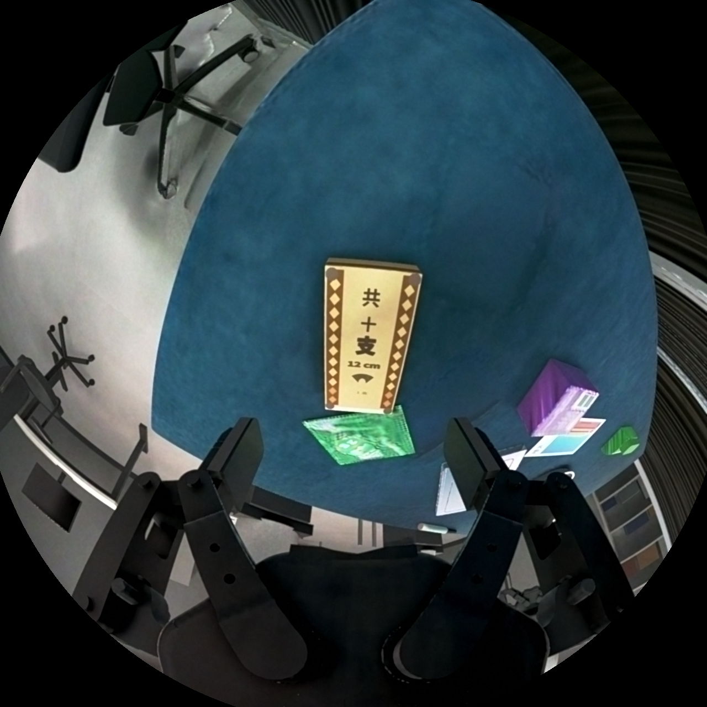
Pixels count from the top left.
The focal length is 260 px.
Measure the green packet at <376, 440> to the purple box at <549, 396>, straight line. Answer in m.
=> 0.177 m
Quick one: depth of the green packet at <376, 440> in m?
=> 0.254 m
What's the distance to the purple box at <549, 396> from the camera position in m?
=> 0.185 m
